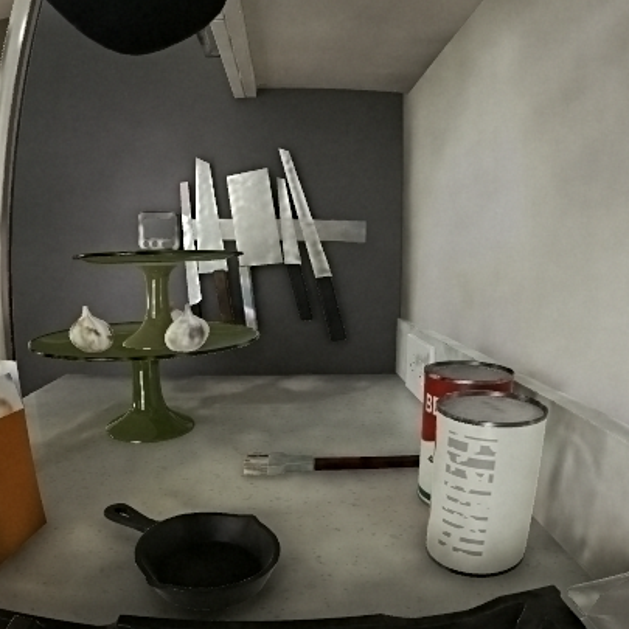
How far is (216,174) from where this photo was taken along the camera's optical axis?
2.649 feet

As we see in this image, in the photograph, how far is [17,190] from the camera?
2.581ft

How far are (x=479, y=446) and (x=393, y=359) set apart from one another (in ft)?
1.974

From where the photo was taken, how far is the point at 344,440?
530 millimetres

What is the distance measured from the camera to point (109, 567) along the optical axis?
0.273 m

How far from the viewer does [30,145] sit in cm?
77.9

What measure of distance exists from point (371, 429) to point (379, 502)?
18.7 centimetres

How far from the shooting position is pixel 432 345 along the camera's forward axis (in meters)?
0.632

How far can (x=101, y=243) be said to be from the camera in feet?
2.653

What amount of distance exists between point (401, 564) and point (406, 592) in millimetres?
31

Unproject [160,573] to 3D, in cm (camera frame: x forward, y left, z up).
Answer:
(26.8, 10.4, -16.7)

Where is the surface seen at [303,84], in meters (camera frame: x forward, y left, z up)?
(0.781, 0.025, 0.409)

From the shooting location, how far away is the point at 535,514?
0.329 m

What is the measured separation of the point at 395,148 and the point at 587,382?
2.052ft

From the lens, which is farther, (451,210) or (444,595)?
(451,210)

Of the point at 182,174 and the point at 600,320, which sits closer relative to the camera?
the point at 600,320
